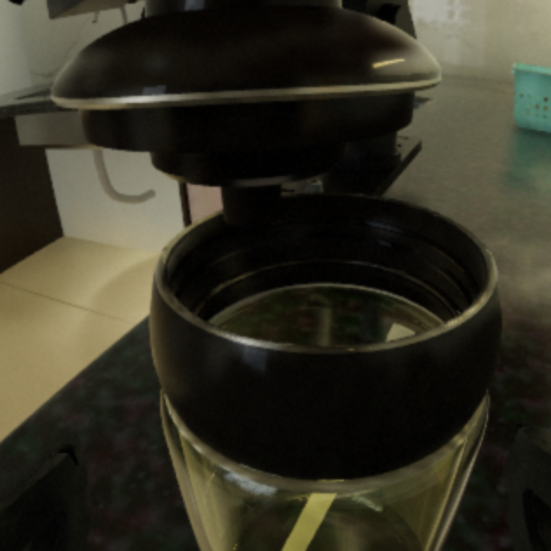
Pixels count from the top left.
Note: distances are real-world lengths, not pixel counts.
Between point column 374, row 225 and point column 70, row 122, the distance is 164.0 centimetres.
From the camera, the teal plastic basket at pixel column 525, row 84 is more distant than the black lid at pixel column 251, row 86 by 58.0 centimetres.
Point column 412, row 356 has a depth from the camera of 5.6 centimetres.
